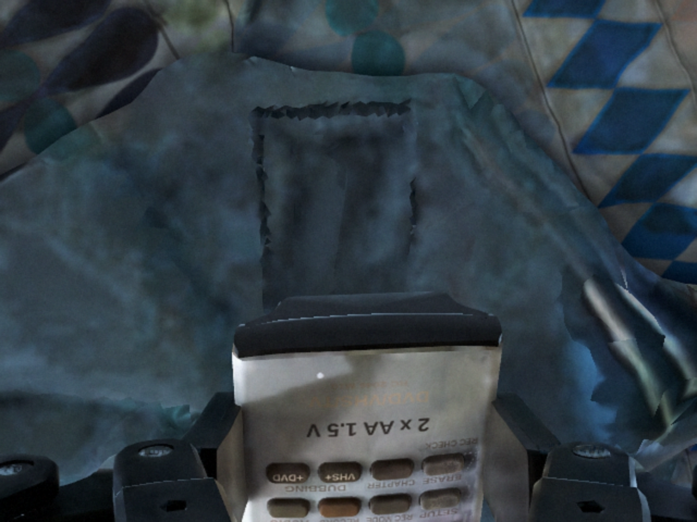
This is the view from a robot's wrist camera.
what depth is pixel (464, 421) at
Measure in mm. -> 140
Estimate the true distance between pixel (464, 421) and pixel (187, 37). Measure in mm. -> 149
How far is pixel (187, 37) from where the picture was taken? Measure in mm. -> 224
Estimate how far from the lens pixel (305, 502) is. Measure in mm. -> 144
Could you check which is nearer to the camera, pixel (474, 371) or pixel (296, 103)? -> pixel (474, 371)
